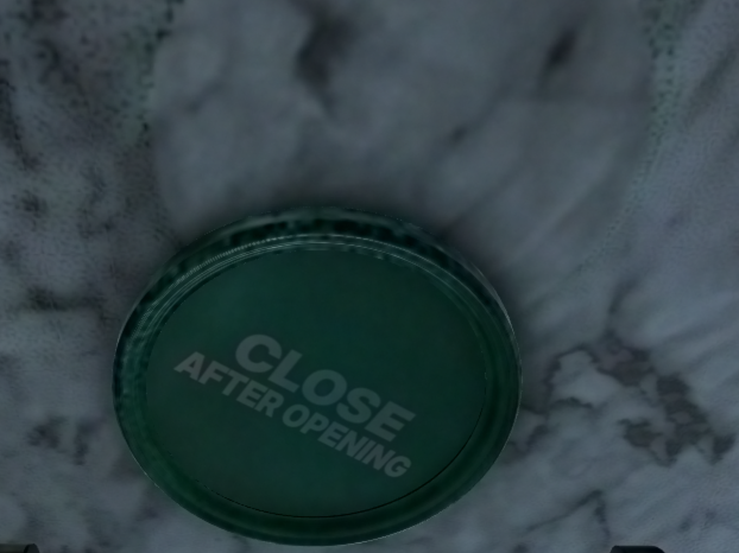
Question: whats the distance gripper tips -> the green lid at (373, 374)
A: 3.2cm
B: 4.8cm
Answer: B

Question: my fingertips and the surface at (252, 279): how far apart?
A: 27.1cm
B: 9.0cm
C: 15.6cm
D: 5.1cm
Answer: D

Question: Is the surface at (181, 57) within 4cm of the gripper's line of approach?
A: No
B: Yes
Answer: A

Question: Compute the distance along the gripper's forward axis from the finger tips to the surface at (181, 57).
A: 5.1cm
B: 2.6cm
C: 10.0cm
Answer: A

